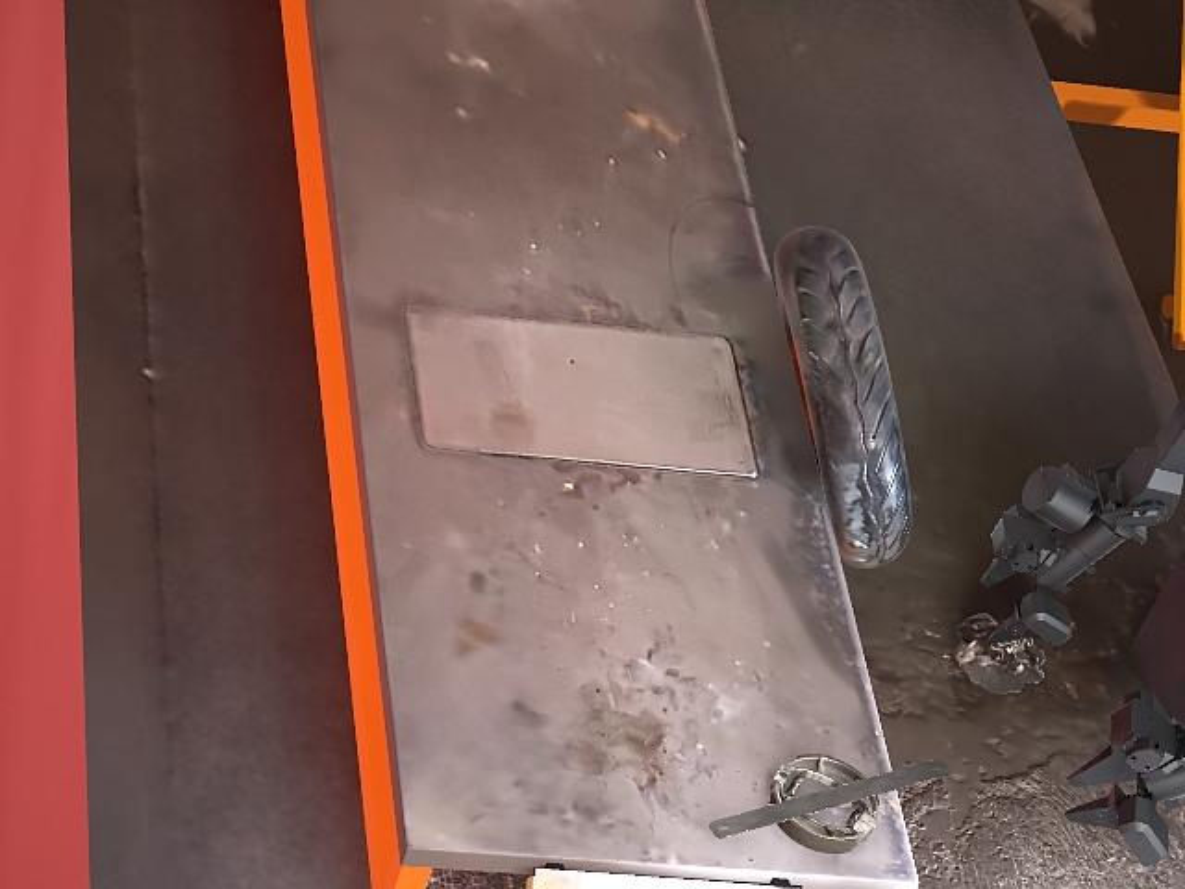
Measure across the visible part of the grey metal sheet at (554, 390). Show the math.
True size: about 39.0 cm
Endpoints: (413, 375), (740, 410)
Size in pixels = sqrt((740 - 413)^2 + (410 - 375)^2) = 329 px
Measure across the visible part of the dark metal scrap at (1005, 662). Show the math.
True size: about 10.8 cm
Endpoints: (959, 637), (1040, 681)
Size in pixels = sqrt((1040 - 959)^2 + (681 - 637)^2) = 92 px
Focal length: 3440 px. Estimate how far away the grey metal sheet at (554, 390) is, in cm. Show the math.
Distance from the camera = focal length * true size / size in pixels = 3440 * 39.0 / 329 = 407.8 cm
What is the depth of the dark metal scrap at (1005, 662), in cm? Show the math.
Distance from the camera = focal length * true size / size in pixels = 3440 * 10.8 / 92 = 403.8 cm
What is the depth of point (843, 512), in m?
3.914
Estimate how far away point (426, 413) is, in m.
3.854
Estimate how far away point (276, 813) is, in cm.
363.3
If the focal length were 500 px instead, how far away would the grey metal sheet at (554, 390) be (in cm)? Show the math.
Distance from the camera = focal length * true size / size in pixels = 500 * 39.0 / 329 = 59.3 cm
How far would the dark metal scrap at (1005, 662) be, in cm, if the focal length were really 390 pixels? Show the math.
Distance from the camera = focal length * true size / size in pixels = 390 * 10.8 / 92 = 45.8 cm
